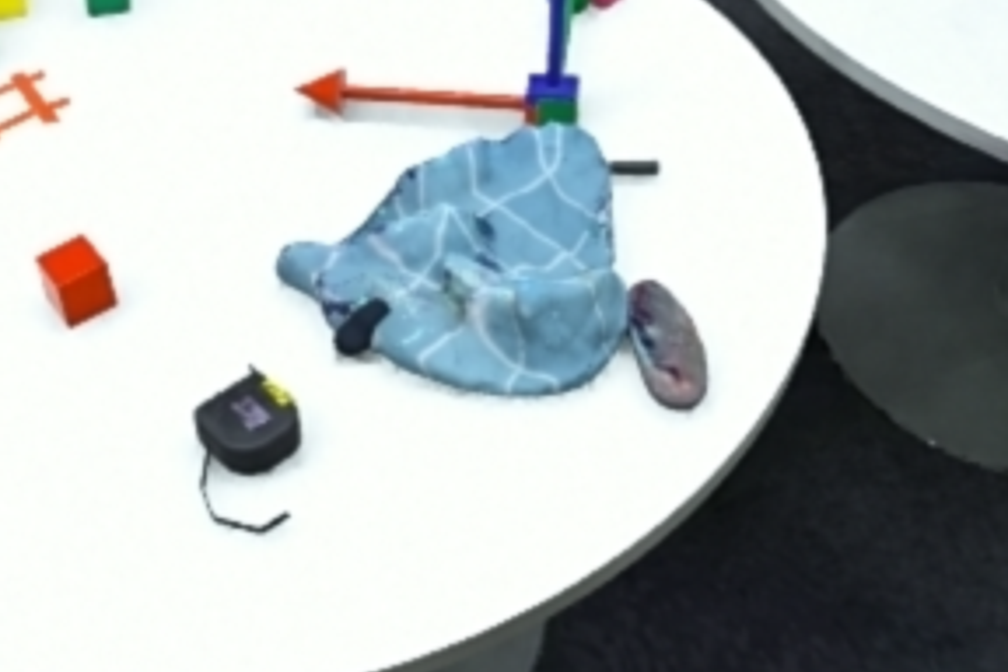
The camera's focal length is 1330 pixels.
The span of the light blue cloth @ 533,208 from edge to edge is 26.1 cm.
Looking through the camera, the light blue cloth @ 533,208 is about 114.8 cm away.
